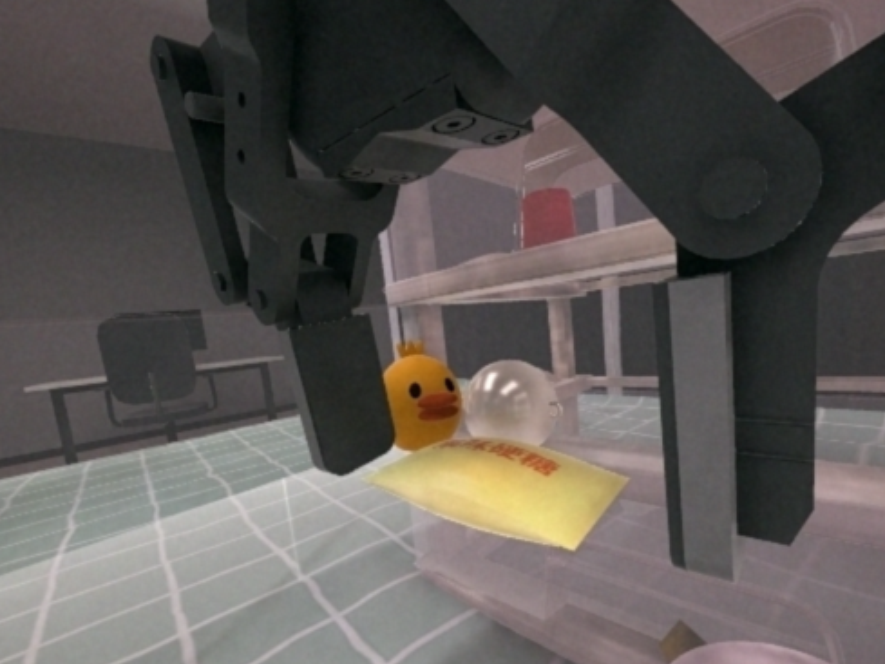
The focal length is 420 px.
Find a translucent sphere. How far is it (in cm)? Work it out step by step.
Location: (491, 391)
Opposite edges: (465, 392), (562, 409)
Span in the image = √((562 − 465)² + (409 − 392)²) = 98 px
Actual span ≈ 2.9 cm
Depth = focal length × actual span / span in the image = 420 × 2.9 / 98 = 12.4 cm
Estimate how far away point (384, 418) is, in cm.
11.4
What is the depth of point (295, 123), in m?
0.073
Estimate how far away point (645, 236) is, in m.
0.099
